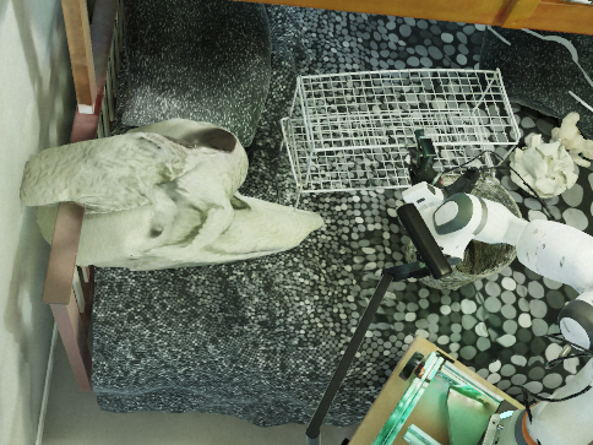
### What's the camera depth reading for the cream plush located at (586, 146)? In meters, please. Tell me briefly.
Around 2.43 m.

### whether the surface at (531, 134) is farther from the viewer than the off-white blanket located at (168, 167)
Yep

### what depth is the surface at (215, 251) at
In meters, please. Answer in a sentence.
It's 2.10 m away.

